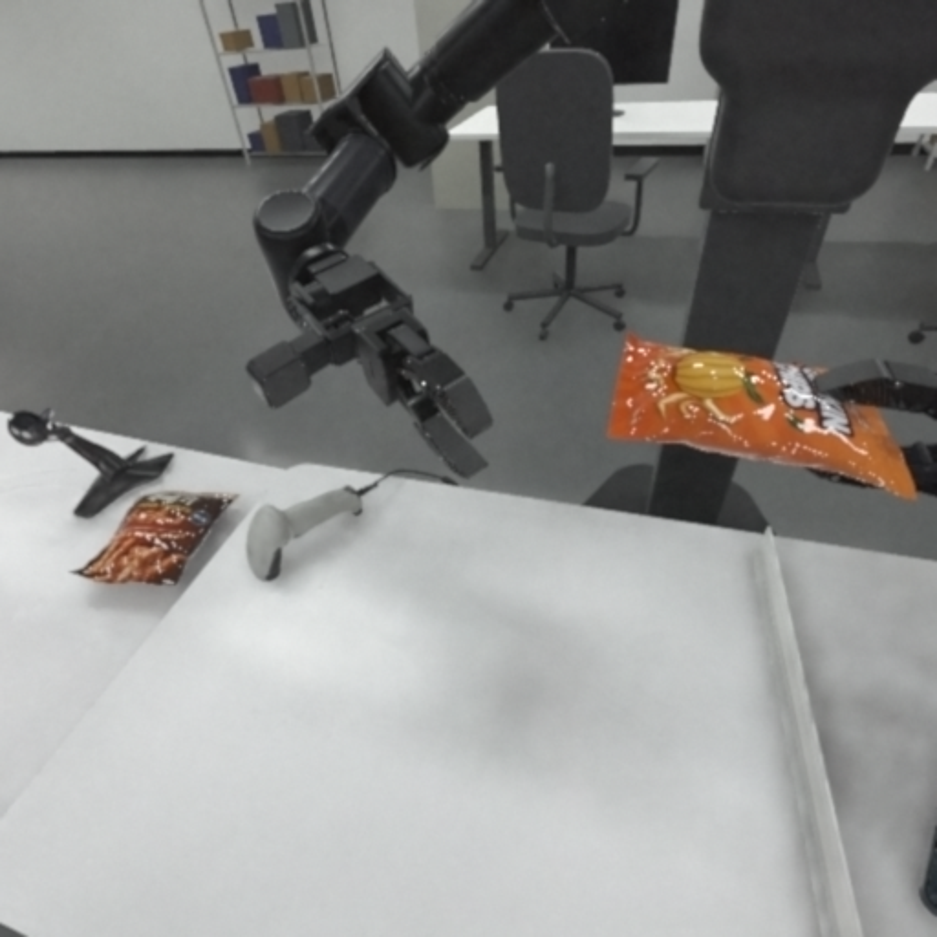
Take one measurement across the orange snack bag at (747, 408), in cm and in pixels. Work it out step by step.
True span ≈ 21.4 cm
Edges: (618, 382), (893, 438)
Span in the image = √((893 − 618)² + (438 − 382)²) = 281 px
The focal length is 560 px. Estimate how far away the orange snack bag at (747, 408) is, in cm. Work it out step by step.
Distance from the camera = focal length × true span / span in the image = 560 × 21.4 / 281 = 42.6 cm
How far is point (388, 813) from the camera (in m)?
0.517
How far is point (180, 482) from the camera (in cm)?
96.5
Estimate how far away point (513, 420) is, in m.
2.218
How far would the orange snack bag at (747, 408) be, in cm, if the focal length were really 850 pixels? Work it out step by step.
Distance from the camera = focal length × true span / span in the image = 850 × 21.4 / 281 = 64.7 cm
